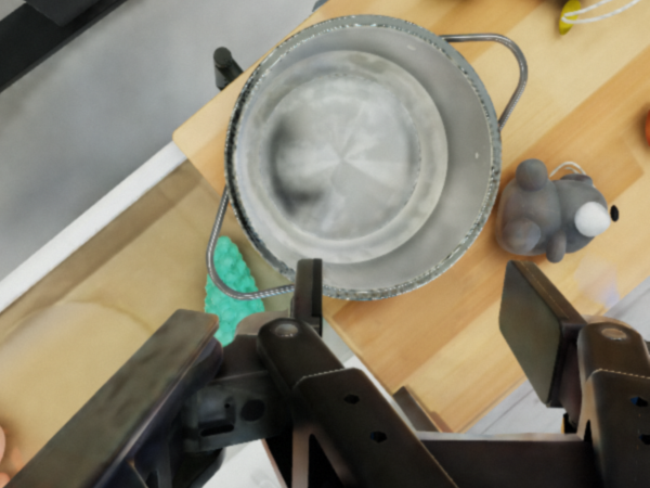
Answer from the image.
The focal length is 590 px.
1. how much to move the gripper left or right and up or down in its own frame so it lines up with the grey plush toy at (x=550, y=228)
0.106 meters right; 0.039 meters down
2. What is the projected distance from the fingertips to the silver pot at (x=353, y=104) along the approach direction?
0.176 meters
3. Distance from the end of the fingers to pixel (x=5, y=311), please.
0.323 meters
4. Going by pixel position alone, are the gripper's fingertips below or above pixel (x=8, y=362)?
Above
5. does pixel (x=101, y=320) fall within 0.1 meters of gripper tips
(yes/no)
No
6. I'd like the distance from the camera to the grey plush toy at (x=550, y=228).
0.321 meters
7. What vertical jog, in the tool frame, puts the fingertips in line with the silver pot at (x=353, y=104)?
0.023 meters up
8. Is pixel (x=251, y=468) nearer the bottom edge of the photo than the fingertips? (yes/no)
Yes
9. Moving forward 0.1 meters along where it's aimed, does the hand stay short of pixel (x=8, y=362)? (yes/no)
Yes
